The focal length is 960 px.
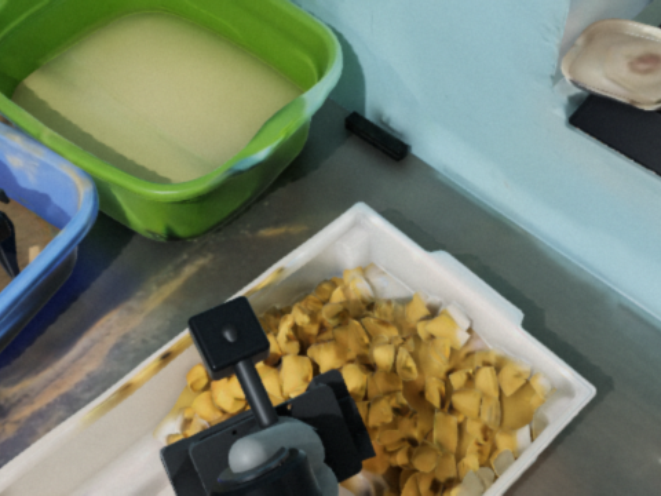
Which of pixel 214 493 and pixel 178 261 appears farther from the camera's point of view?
pixel 178 261

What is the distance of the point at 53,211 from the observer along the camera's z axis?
102.9 cm

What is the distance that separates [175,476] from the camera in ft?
2.085

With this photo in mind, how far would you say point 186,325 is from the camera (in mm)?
994

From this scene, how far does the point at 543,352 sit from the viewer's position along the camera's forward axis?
858 millimetres

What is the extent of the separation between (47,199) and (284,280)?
11.07 inches

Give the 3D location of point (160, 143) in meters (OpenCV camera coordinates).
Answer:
(-0.189, -0.115, 1.074)

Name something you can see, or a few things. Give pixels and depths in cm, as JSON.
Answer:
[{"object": "small black block", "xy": [398, 146], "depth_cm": 111.8}, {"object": "white tray", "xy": [488, 313], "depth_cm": 88.7}, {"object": "raw dumpling", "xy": [448, 438], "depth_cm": 83.3}]

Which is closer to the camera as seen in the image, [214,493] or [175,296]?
[214,493]

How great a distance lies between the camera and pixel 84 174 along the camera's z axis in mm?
970

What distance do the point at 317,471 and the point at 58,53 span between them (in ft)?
2.486

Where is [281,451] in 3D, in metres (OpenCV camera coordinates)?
(-0.027, 0.112, 0.533)

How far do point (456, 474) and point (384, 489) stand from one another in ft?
0.268

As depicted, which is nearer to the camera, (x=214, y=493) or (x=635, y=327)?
(x=214, y=493)

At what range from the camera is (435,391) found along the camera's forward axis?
86.8cm

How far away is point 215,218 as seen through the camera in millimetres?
1031

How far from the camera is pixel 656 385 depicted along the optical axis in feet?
3.114

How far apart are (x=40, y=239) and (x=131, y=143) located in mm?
143
